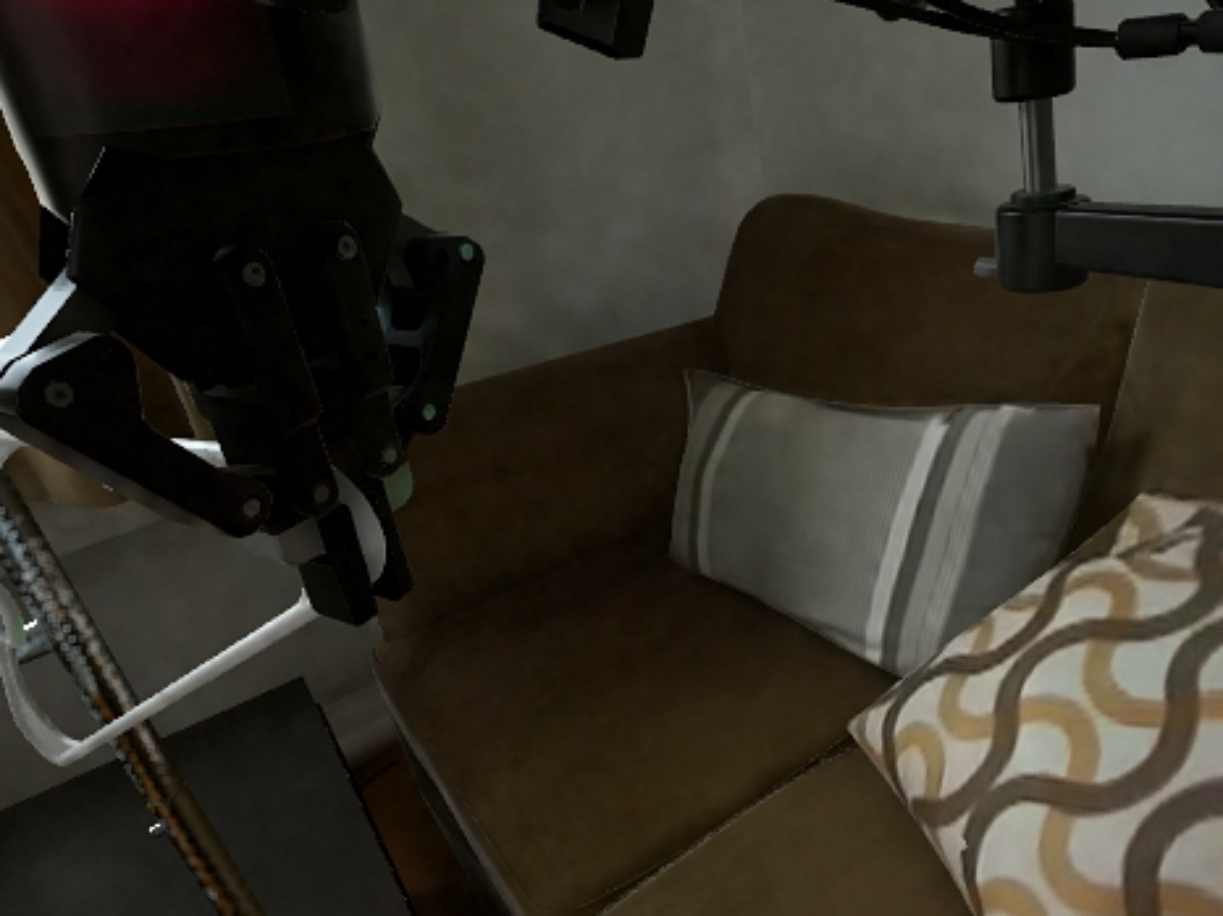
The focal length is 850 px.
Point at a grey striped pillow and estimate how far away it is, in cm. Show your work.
Position in the image: (967, 497)
Edge pixels: (866, 661), (888, 407)
Size in the image = sqrt((888 - 866)^2 + (661 - 407)^2) = 255 px
Real size: about 32.1 cm
Depth = focal length * real size / size in the image = 850 * 32.1 / 255 = 107.0 cm
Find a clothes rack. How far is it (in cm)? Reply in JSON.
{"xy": [148, 749], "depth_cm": 53.3}
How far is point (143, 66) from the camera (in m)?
0.153
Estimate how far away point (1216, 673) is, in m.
0.665
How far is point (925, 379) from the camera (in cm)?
113.1
